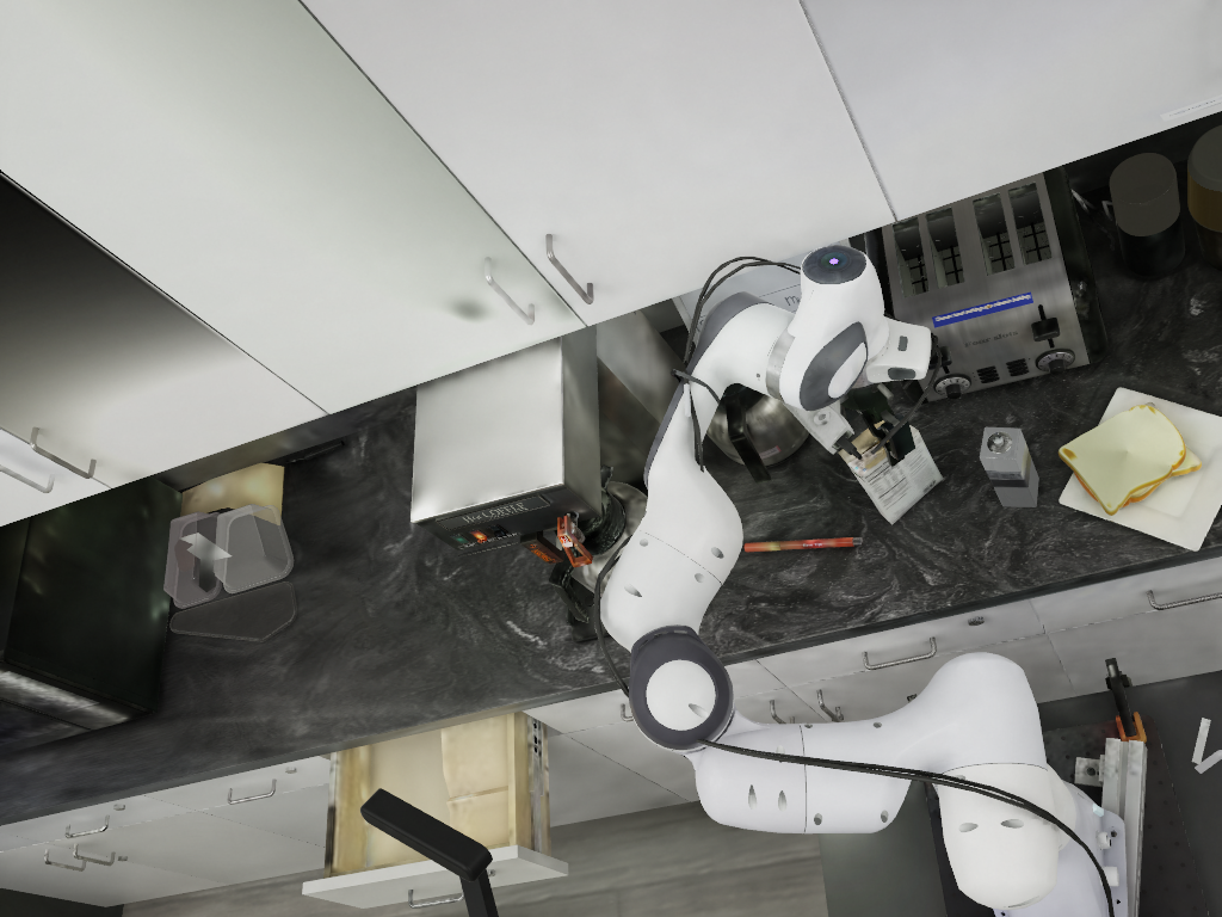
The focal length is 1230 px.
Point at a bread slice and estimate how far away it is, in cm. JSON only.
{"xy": [1114, 456], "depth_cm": 158.4}
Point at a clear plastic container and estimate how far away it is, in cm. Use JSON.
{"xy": [233, 540], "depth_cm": 224.3}
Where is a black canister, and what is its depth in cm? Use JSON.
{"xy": [1142, 210], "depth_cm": 160.1}
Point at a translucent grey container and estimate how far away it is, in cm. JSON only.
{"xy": [1013, 474], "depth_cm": 157.7}
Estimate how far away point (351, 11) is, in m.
1.107
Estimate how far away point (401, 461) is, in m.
2.218
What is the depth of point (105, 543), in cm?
221.2
